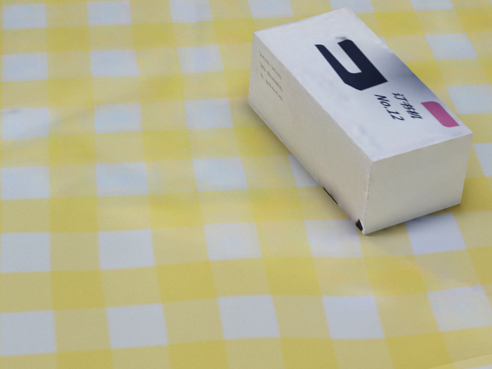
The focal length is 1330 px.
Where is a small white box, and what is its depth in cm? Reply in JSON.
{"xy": [355, 147], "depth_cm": 70.6}
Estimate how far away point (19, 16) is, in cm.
87.3
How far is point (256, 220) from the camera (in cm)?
73.3
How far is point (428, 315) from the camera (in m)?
0.683
